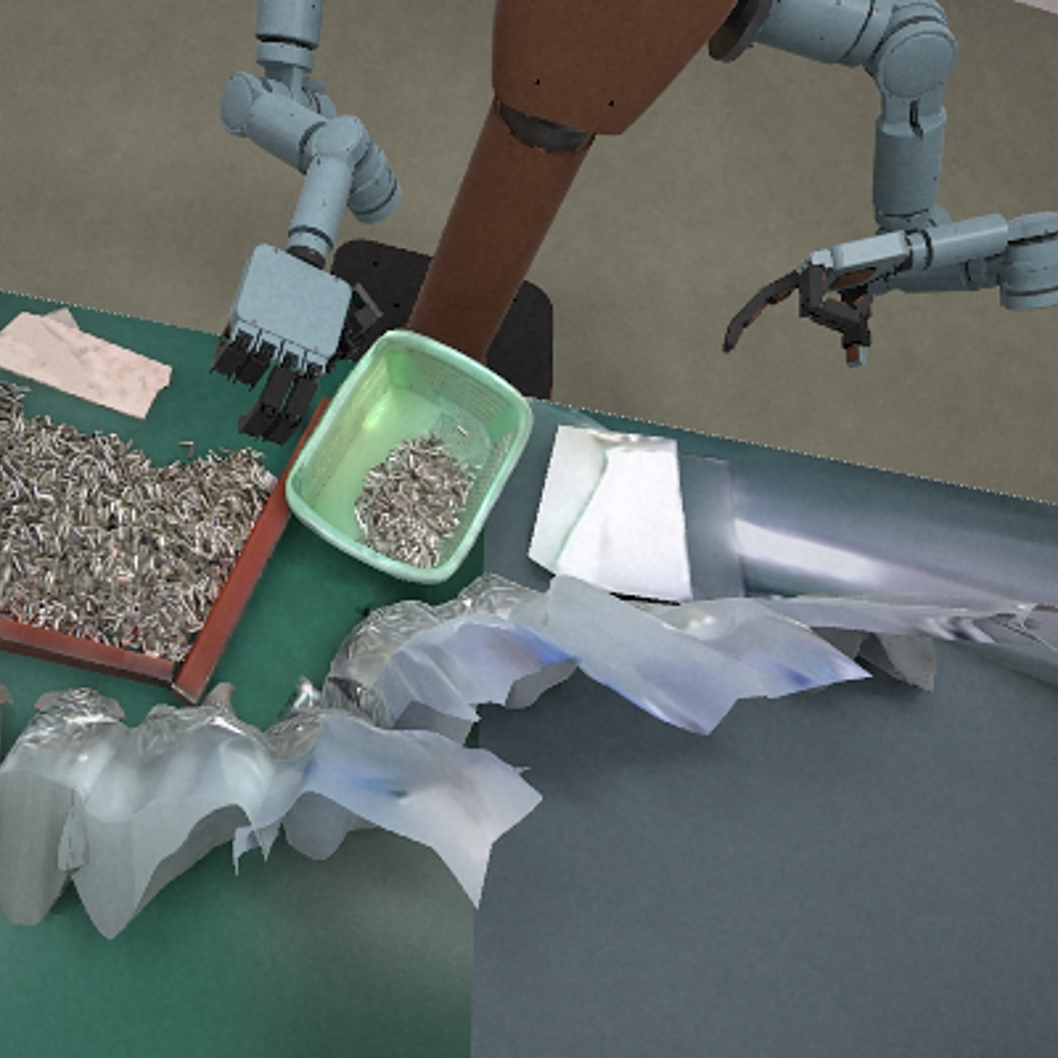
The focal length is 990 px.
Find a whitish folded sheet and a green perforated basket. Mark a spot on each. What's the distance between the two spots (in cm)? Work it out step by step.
Whitish folded sheet: at (64, 361), depth ≈ 116.8 cm
Green perforated basket: at (406, 390), depth ≈ 126.8 cm
Difference across the image ≈ 40.4 cm
Depth difference = 126.8 - 116.8 = 10.0 cm
Total distance = sqrt(difference across the image^2 + depth difference^2) = sqrt(40.4^2 + 10.0^2) = 41.6 cm
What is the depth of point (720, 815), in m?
1.109
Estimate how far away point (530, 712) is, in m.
1.111
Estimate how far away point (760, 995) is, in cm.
102.7
